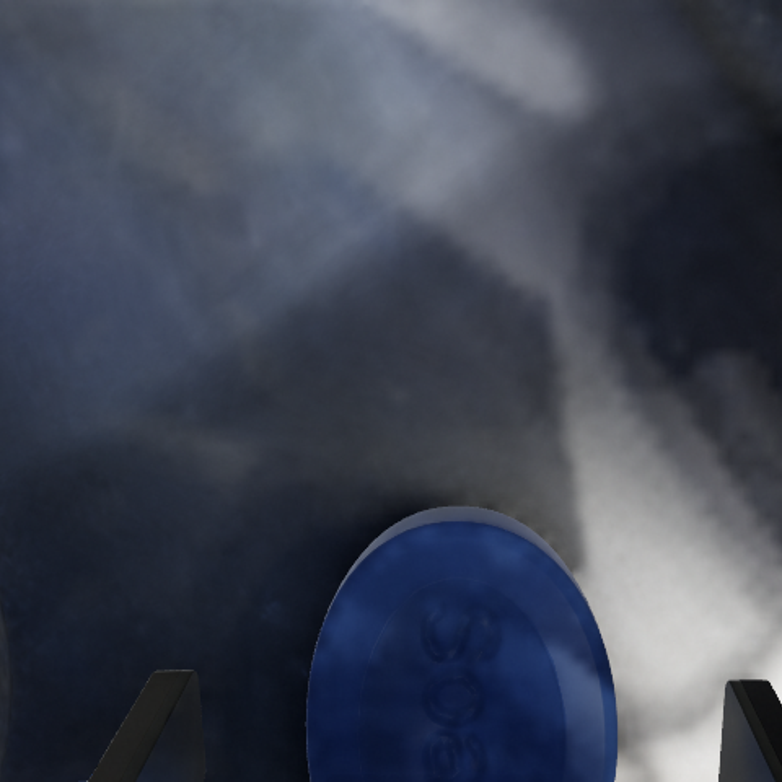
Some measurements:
Query: how to center the jaws on pixel 284,590? left or right, up or down, how much
Answer in a sentence.
Result: Move 3.6 cm to the left and 0.5 cm up to align with pixel 284,590.
Query: Shift needed to aim at pixel 680,748, excluding any forward motion? Answer in a sentence.
Result: Adjust 4.3 cm to the right and 2.6 cm down.
Query: Give the depth of pixel 284,590 relative to the camera. Tell me briefly.
Result: 21.8 cm, roughly.
Query: Determine the axial distance between the fingertips and pixel 680,748. Tell me briefly.
Result: 2.0 cm forward.
